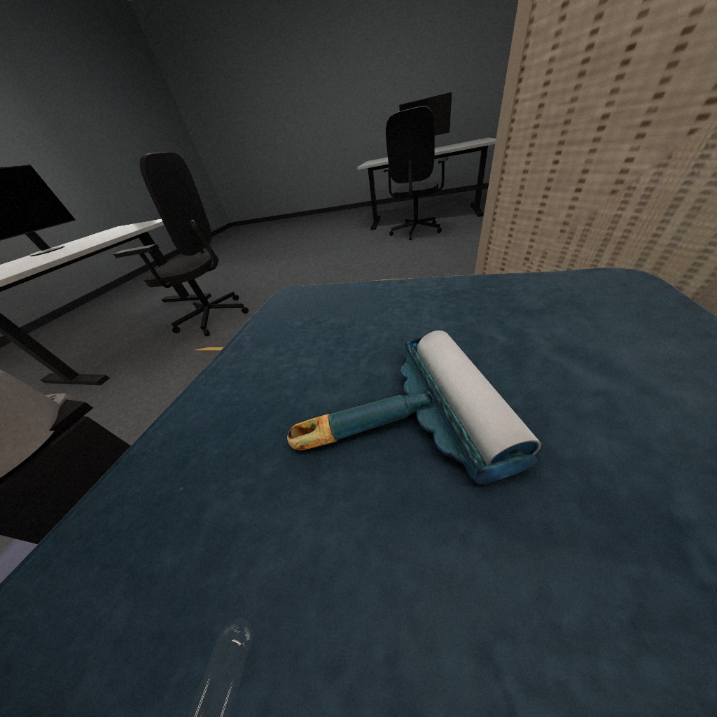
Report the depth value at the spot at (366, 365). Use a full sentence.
In camera coordinates, the spot at (366, 365) has a depth of 0.349 metres.

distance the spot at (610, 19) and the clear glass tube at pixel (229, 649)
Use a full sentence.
Measured point to point, the spot at (610, 19) and the clear glass tube at pixel (229, 649) are 0.853 metres apart.

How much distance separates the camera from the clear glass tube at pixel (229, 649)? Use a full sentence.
The distance between the lens and the clear glass tube at pixel (229, 649) is 0.139 metres.

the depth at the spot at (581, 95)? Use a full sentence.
The depth of the spot at (581, 95) is 0.435 metres.

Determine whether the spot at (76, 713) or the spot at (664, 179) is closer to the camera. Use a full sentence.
Depth-wise, of the spot at (76, 713) and the spot at (664, 179), the nearer is the spot at (76, 713).

